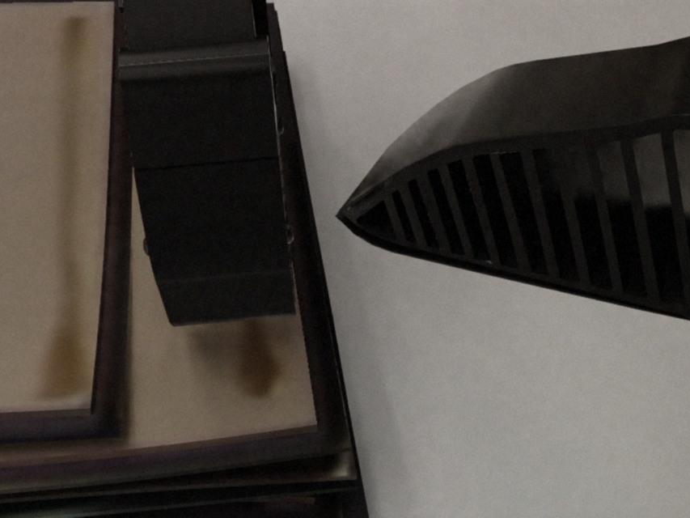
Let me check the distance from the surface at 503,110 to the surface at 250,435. about 6 in
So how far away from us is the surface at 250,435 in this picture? about 11 in
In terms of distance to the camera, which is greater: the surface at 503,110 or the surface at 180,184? the surface at 180,184
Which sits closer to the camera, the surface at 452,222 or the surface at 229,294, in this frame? the surface at 452,222
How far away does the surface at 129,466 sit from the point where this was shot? about 11 in
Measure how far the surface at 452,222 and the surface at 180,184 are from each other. about 4 in
